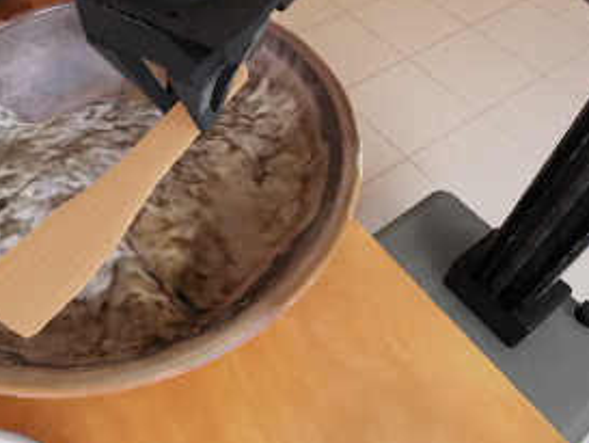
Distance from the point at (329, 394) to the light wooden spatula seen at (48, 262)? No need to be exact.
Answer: 18 centimeters.
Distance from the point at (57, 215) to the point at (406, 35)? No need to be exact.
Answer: 168 centimeters.
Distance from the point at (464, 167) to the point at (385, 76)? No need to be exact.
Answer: 39 centimeters.
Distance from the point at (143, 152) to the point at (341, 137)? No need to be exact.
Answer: 12 centimeters.
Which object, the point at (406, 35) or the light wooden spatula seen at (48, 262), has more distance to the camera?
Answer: The point at (406, 35).
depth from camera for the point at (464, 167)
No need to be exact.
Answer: 144 centimeters.
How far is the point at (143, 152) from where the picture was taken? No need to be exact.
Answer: 28 centimeters.
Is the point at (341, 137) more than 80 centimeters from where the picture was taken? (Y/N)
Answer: N.
